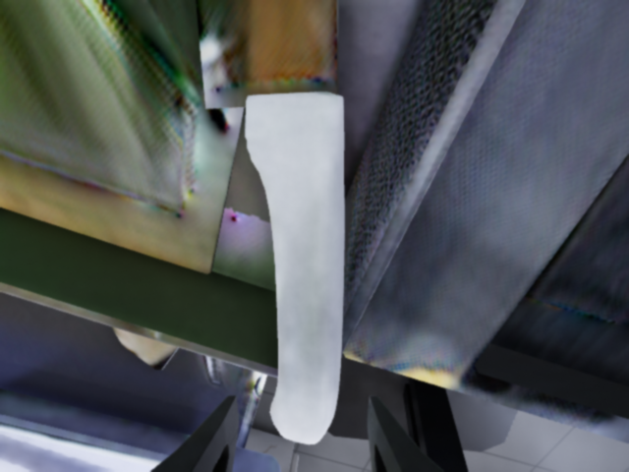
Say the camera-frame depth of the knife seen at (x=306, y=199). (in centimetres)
Roughly 11.3 centimetres

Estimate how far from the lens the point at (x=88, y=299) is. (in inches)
Roughly 6.2 inches

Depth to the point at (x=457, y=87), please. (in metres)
Roughly 0.100 metres

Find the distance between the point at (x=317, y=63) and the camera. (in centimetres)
Roughly 10.6 centimetres

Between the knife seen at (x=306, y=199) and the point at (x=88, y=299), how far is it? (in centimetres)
Roughly 11.5 centimetres

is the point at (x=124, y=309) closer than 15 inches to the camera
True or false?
True

